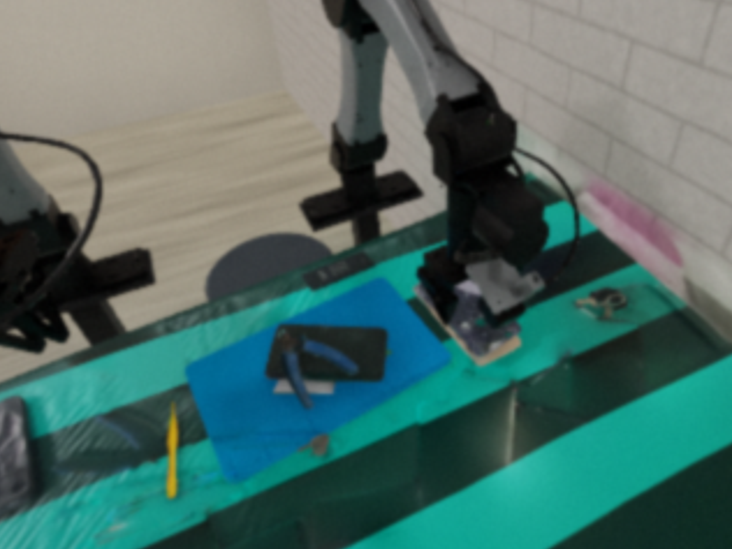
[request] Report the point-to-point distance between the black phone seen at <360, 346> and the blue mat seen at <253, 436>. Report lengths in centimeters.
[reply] Around 15.4 cm, point to point.
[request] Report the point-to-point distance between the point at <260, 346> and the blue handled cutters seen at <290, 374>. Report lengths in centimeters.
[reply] Around 9.2 cm, point to point.
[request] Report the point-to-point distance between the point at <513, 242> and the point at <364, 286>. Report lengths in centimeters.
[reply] Around 32.7 cm, point to point.
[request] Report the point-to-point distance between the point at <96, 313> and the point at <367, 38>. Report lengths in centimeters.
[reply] Around 58.5 cm, point to point.
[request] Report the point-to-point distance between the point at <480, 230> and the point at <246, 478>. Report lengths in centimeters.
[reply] Around 36.0 cm, point to point.
